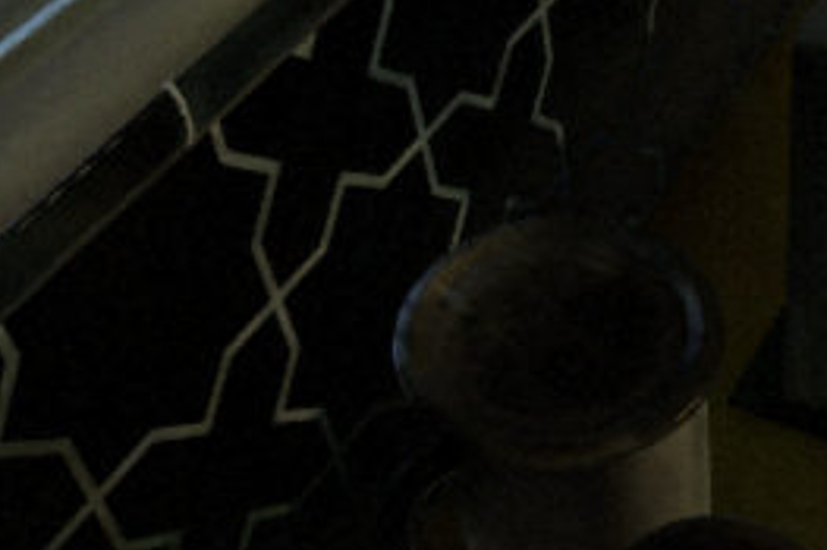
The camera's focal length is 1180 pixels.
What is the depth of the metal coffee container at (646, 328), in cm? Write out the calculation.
True size ≈ 13.1 cm
Edges: (393, 342), (726, 342)
Size in pixels = 726 - 393 = 333 px
Depth = focal length * true size / size in pixels = 1180 * 13.1 / 333 = 46.4 cm
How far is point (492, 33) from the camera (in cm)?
55.7
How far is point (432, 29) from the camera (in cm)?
51.7
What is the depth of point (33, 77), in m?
0.429
